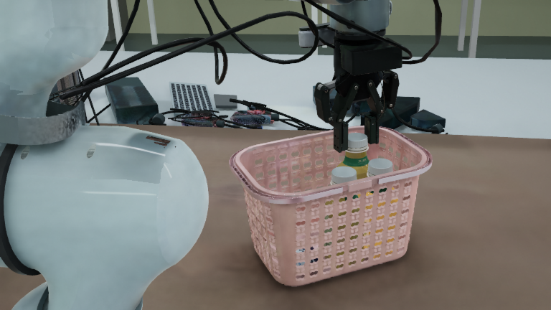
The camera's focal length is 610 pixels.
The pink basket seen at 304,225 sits 34 inches from the camera.
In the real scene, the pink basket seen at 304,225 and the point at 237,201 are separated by 13 inches, point to point.
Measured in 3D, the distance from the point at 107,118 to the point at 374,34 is 41 inches.
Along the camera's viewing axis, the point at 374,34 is 32 inches out.
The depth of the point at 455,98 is 69 inches.
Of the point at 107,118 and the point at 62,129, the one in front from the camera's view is the point at 62,129.
